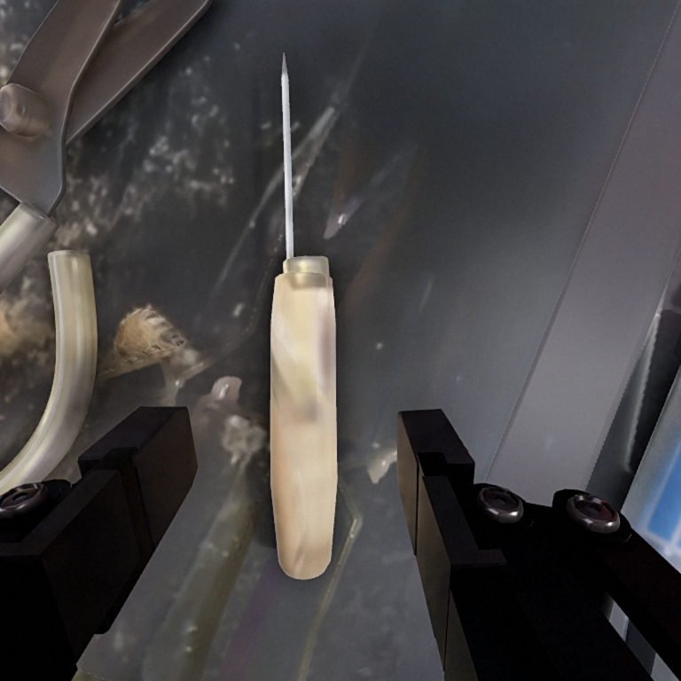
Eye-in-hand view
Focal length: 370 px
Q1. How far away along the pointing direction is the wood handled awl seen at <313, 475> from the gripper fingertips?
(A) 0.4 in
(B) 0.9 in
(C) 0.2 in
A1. B

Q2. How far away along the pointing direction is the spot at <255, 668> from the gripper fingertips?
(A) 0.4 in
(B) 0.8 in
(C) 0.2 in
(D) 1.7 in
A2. B

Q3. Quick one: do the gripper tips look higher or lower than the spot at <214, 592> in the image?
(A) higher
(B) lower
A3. A

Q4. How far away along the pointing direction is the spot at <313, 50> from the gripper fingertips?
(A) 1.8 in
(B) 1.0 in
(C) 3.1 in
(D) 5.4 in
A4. C

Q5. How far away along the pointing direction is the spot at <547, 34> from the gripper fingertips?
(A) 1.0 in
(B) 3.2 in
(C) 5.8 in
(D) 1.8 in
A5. B

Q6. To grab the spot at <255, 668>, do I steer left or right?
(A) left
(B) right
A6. A

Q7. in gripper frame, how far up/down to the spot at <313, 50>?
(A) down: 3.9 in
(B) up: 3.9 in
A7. B

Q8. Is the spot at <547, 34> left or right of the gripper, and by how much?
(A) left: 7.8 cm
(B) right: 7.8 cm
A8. B

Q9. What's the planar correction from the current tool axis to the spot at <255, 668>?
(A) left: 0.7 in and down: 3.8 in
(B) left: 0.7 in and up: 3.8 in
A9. A

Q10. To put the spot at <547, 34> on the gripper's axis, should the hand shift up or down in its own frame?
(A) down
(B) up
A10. B

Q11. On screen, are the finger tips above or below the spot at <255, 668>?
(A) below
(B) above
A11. B

